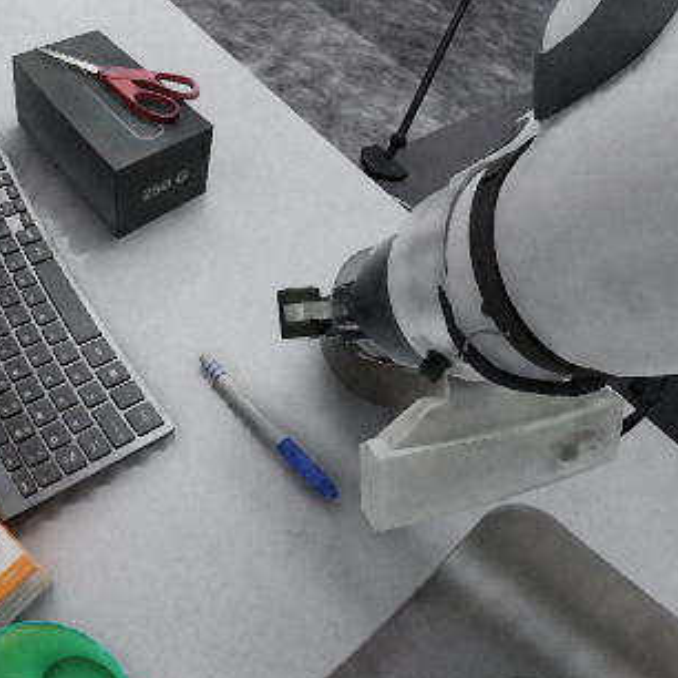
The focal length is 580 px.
Could you estimate how far the black keyboard at <63, 375> is from the camera?
A) 93 mm B) 184 mm C) 719 mm D) 364 mm
D
What depth does the camera see pixel <298, 98> at?
A) 13380 mm B) 7232 mm C) 2113 mm D) 3909 mm
C
What's the z-distance of the red scissors at <111, 78> from the camera?
A) 684 mm B) 282 mm C) 440 mm D) 181 mm
C
I'm checking: pixel <182, 477> further than 200 mm from the camera?
A) No B) Yes
B
